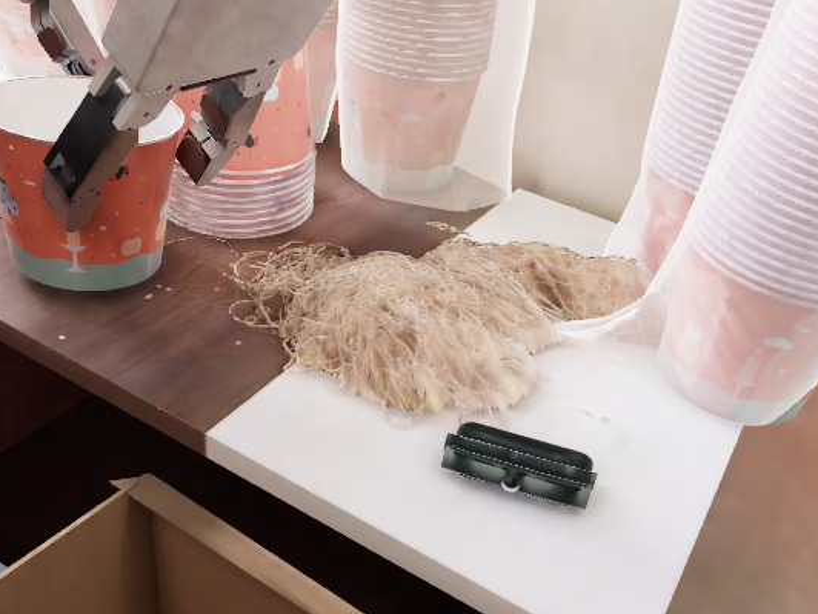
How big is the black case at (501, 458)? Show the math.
True size ≈ 11.1 cm
Edge pixels: (444, 442), (593, 485)
Size in pixels = √((593 − 444)² + (485 − 442)²) = 155 px
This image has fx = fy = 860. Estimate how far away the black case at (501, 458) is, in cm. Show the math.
Distance from the camera = focal length × true size ÷ size in pixels = 860 × 11.1 ÷ 155 = 61.6 cm
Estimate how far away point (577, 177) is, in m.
1.004
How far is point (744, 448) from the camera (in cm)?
105.4
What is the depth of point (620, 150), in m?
0.958
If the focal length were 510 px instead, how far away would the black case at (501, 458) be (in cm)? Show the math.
Distance from the camera = focal length × true size ÷ size in pixels = 510 × 11.1 ÷ 155 = 36.5 cm
